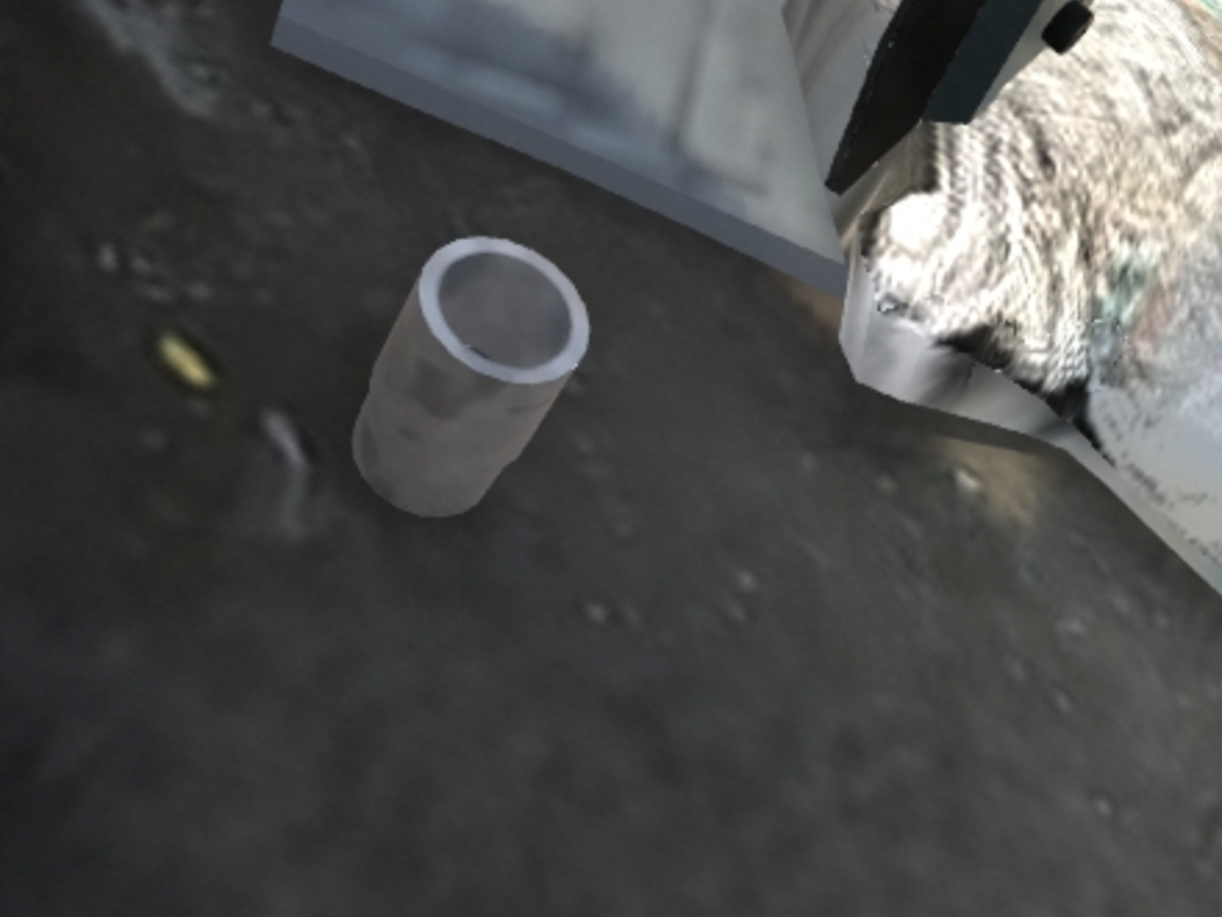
Q1. I'm wondering whether the short grey hollow cylinder at (454, 390) is less wide than 50 millimetres. Return a boolean.
A1. true

Q2. Could you tell me how long the short grey hollow cylinder at (454, 390) is in the real world?
A2. 47 millimetres

Q3. Estimate the distance between the camera and the short grey hollow cylinder at (454, 390).
A3. 308 millimetres

